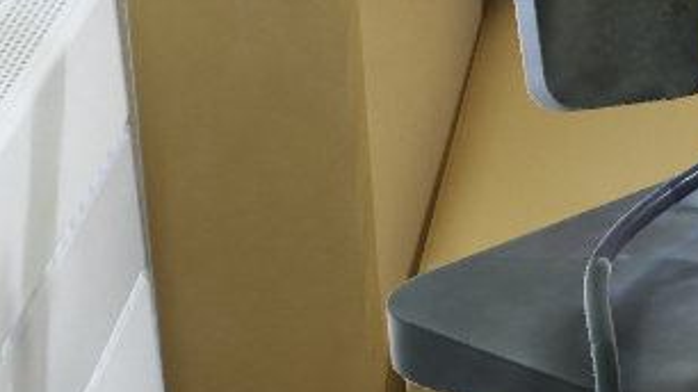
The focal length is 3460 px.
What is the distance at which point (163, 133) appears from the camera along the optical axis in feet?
5.35

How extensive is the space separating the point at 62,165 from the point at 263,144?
155mm

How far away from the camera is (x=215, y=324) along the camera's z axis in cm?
166.1

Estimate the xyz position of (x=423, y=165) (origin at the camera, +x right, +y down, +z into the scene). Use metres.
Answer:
(0.039, -0.016, 1.835)

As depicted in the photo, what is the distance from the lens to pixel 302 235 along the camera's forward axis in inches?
64.56

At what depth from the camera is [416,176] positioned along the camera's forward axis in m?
1.80

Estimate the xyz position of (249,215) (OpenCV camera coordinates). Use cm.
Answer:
(-4.7, 0.9, 163.9)

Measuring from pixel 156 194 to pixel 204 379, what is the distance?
9.6 centimetres

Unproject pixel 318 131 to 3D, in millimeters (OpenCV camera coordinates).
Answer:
(-14, -30, 1620)

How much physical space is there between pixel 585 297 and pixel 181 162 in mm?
852

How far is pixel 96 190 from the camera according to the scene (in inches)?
61.53

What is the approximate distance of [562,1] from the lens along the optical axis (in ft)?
1.28

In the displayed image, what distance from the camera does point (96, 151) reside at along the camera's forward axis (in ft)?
5.13

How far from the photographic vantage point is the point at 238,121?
1.62m

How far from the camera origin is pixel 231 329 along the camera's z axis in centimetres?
166.1

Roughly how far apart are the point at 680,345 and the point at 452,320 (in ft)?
0.19
